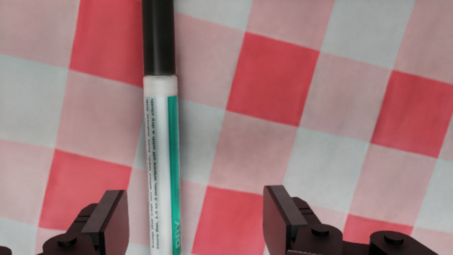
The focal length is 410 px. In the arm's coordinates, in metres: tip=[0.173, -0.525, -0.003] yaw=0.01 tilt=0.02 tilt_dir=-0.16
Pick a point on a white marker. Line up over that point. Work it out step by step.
White marker: pixel (170, 213)
Where the gripper would land: (193, 164)
Offset right in the picture: about -0.012 m
Offset up in the picture: about -0.021 m
Picture right, in the arm's axes = (cos(yaw), sin(yaw)) = (cos(0.01), sin(0.01)) = (1.000, 0.010)
Picture up, in the arm's axes = (-sin(yaw), cos(yaw)) = (-0.010, 1.000)
Move = offset right * picture right + offset up * picture up = -0.012 * (1.000, 0.010) + (-0.021) * (-0.010, 1.000) = (-0.012, -0.021) m
Goal = tip + move = (0.173, -0.525) + (-0.012, -0.021) = (0.161, -0.546) m
Length of the move = sqrt((-0.012)^2 + (-0.021)^2) = 0.024 m
Lined up to begin with (within 0.02 m)? 0.024 >= 0.02, so no
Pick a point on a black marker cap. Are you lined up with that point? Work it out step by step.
Black marker cap: pixel (158, 51)
Where the gripper would land: (193, 164)
Offset right in the picture: about -0.014 m
Offset up in the picture: about 0.059 m
Picture right, in the arm's axes = (cos(yaw), sin(yaw)) = (cos(0.01), sin(0.01)) = (1.000, 0.010)
Picture up, in the arm's axes = (-sin(yaw), cos(yaw)) = (-0.010, 1.000)
Move = offset right * picture right + offset up * picture up = -0.014 * (1.000, 0.010) + 0.059 * (-0.010, 1.000) = (-0.015, 0.059) m
Goal = tip + move = (0.173, -0.525) + (-0.015, 0.059) = (0.158, -0.466) m
Length of the move = sqrt((-0.015)^2 + 0.059^2) = 0.061 m
Lined up (within 0.02 m)? 0.061 >= 0.02, so no
